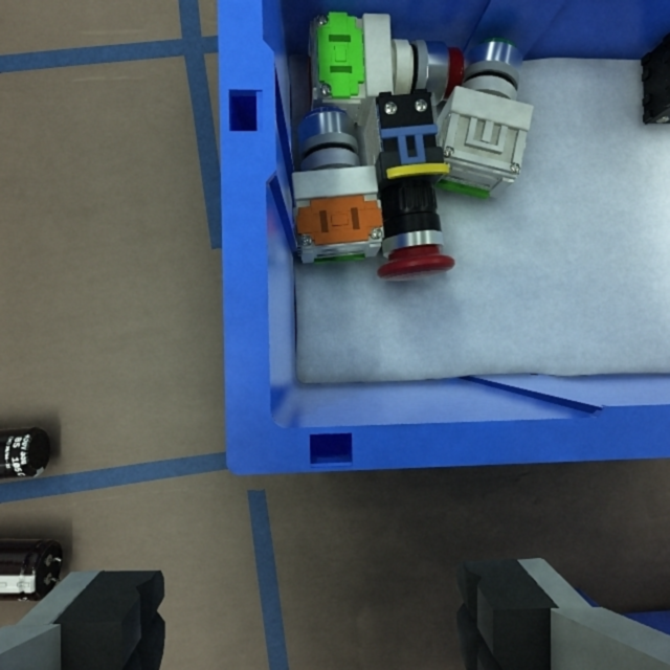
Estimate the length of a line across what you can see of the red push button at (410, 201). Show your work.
Actual size ≈ 8.1 cm
Edge pixels: (400, 94), (418, 278)
Apparent size = √((418 - 400)² + (278 - 94)²) = 185 px
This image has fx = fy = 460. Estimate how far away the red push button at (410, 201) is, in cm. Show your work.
Depth = focal length · actual size / apparent size = 460 · 8.1 / 185 = 20.1 cm
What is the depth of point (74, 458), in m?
0.259
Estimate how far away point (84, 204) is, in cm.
26.3
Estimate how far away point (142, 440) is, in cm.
26.2
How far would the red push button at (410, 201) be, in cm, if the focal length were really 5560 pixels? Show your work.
Depth = focal length · actual size / apparent size = 5560 · 8.1 / 185 = 243.4 cm
